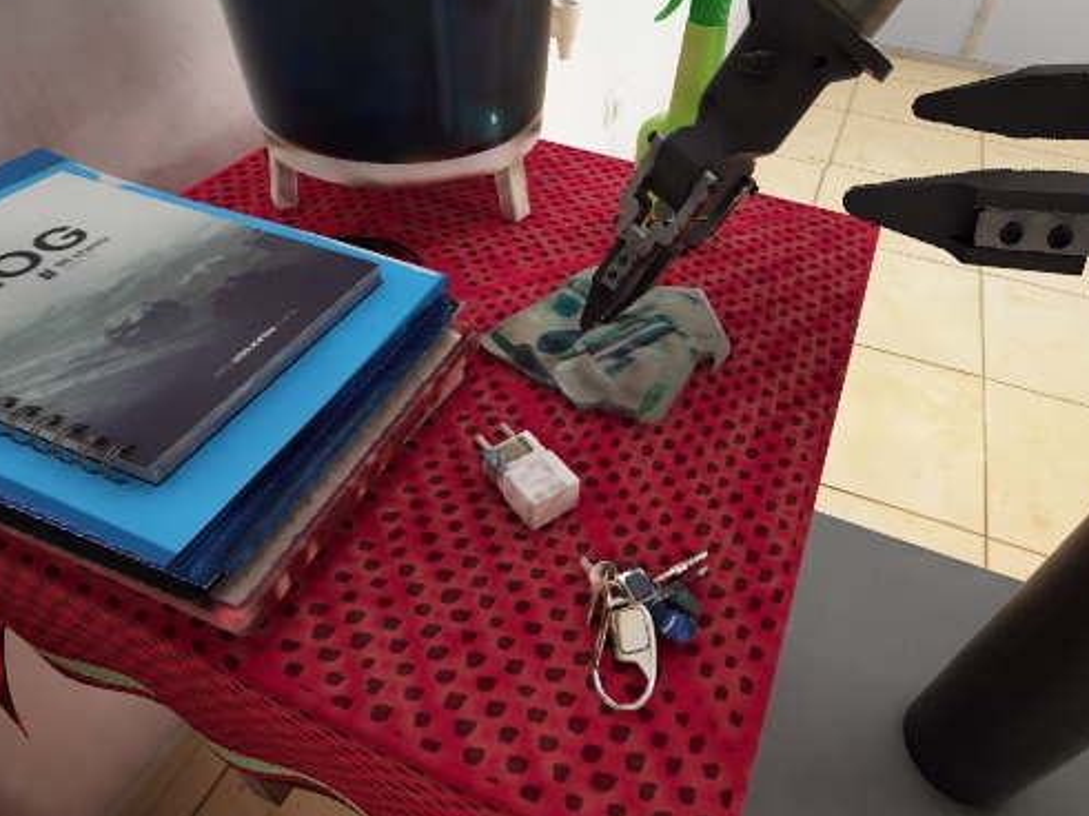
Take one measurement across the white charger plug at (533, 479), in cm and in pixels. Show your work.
True size ≈ 5.3 cm
Opposite edges: (503, 443), (562, 514)
Apparent size = sqrt((562 - 503)^2 + (514 - 443)^2) = 92 px
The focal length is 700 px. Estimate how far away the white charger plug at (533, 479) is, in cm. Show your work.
Distance = focal length * true size / apparent size = 700 * 5.3 / 92 = 40.3 cm
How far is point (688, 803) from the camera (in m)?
0.294
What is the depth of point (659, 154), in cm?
34.2
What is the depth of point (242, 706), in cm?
36.3
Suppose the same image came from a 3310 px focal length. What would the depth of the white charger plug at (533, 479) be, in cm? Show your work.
Distance = focal length * true size / apparent size = 3310 * 5.3 / 92 = 190.7 cm
